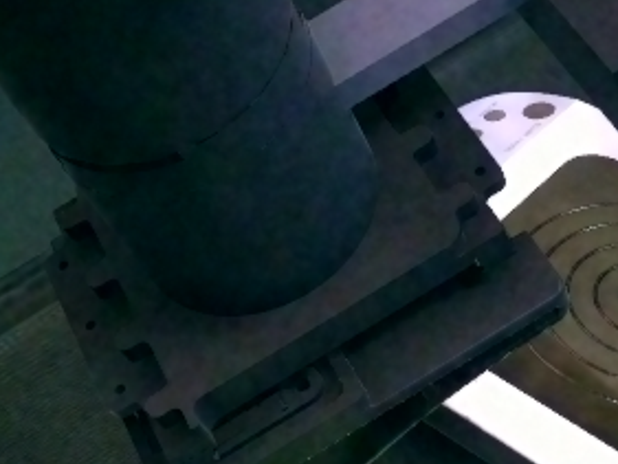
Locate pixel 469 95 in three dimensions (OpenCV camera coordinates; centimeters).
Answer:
(6.6, -5.6, 61.5)

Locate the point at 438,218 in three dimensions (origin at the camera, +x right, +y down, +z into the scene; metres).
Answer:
(0.028, -0.003, 0.322)

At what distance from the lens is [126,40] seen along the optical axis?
0.839 feet

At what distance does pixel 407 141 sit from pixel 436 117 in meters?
0.014

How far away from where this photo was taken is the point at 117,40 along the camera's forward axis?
0.255 metres

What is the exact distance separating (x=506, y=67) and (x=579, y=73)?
0.318 metres

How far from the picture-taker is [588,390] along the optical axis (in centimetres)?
46.0

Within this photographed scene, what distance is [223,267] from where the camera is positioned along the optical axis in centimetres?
30.9

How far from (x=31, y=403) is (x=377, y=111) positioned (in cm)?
20.0

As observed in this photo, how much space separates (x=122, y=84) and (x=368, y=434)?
0.449 feet

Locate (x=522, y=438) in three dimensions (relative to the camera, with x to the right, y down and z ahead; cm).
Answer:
(6.4, 6.2, 44.7)

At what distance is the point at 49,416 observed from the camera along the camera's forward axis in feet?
1.603

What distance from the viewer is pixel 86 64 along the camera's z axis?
0.258 m

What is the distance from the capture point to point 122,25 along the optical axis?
253mm

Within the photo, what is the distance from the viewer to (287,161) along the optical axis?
0.294 metres

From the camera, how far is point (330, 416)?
0.324 metres
